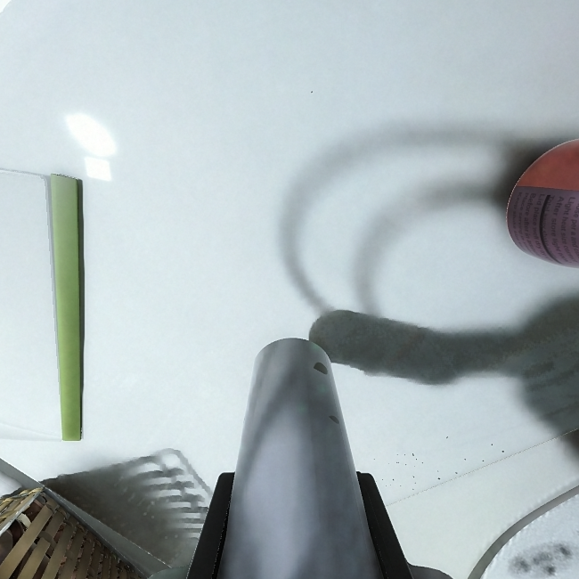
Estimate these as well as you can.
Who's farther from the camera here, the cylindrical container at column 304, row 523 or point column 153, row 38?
Probably point column 153, row 38.
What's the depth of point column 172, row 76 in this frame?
12.2 centimeters or so.
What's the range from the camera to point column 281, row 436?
About 8.7 centimeters from the camera.
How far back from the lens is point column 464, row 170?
It's roughly 14.0 centimeters from the lens.
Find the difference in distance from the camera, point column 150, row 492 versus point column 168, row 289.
It's 8.0 centimeters deeper.
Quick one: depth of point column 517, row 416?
21.3 centimeters from the camera.
